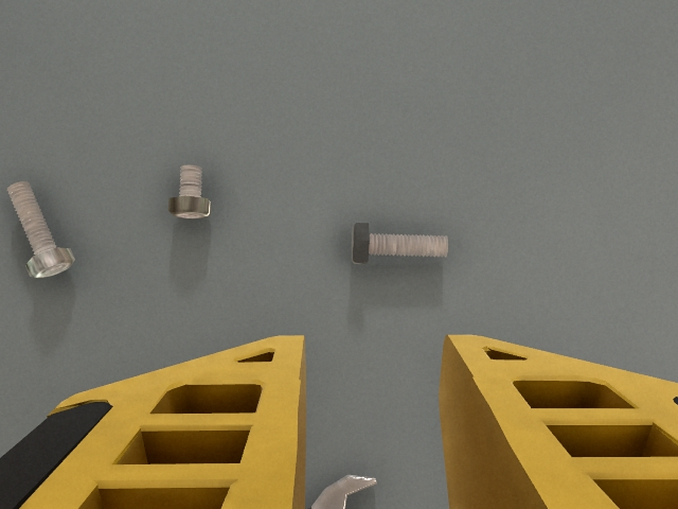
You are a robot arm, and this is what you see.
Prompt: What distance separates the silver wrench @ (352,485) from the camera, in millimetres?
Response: 162 mm

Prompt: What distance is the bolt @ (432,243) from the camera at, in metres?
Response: 0.168 m

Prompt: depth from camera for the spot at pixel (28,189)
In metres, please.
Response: 0.169 m

